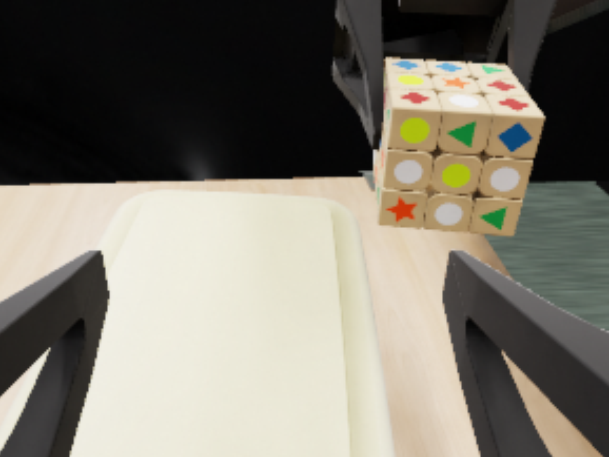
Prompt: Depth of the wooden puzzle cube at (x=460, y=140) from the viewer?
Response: It's about 211 millimeters away.

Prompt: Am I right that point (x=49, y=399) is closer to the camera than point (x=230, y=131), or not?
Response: yes

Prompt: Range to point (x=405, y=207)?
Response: Point (x=405, y=207) sits about 232 millimeters away.

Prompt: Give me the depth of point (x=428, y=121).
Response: 207 millimeters or so.

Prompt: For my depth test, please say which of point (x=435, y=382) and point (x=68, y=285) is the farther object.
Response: Point (x=435, y=382) is deeper.

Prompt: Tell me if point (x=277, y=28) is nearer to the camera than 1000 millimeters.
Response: no

